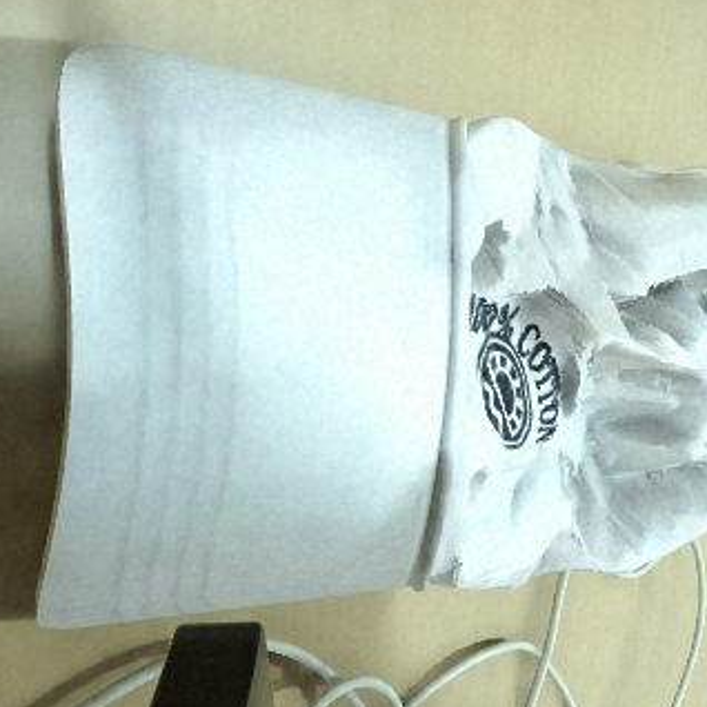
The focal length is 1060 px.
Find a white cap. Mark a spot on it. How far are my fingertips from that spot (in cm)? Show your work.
Where the fingertips would meet: at (551, 672), depth ~ 10.2 cm
White cap: at (556, 345), depth ~ 25.8 cm
Forward = object depth - fingertip depth = 25.8 - 10.2 = 15.6 cm
Right of the fingertips ~ 1.4 cm
Down from the fingertips ~ -4.4 cm
Total distance = sqrt(forward**2 + right**2 + down**2) = sqrt(15.6**2 + 1.4**2 + (-4.4)**2) = 16.3 cm
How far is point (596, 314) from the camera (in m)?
0.262
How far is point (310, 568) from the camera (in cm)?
19.9
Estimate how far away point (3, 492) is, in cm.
19.8
